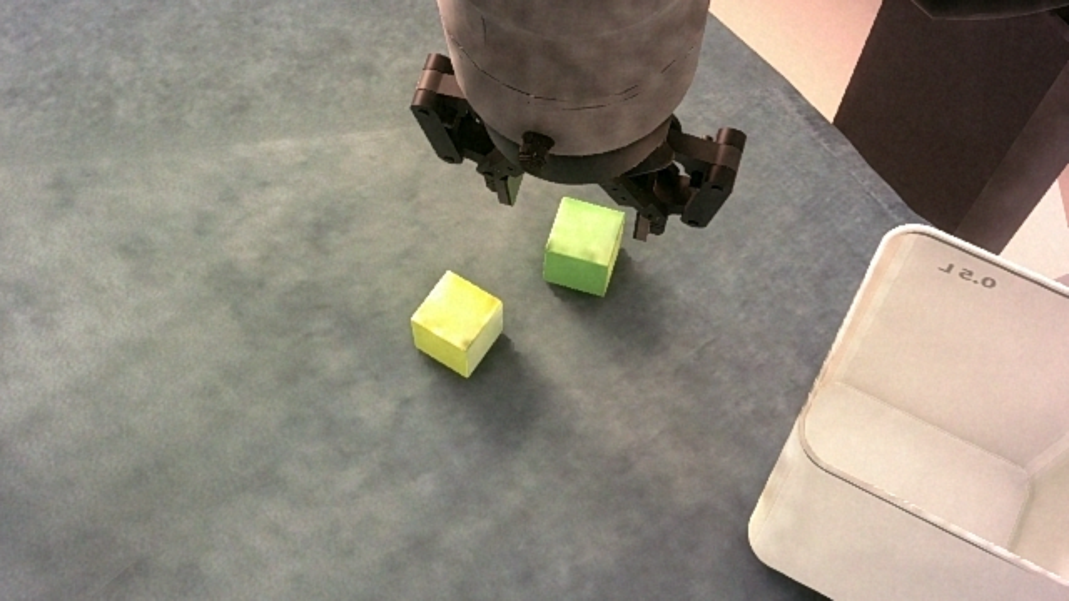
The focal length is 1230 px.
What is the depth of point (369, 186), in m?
0.703
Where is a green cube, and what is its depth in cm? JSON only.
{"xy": [580, 222], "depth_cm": 65.5}
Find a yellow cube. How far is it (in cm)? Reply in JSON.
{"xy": [460, 324], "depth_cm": 62.7}
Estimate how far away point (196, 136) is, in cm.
71.6
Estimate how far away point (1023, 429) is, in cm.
59.8
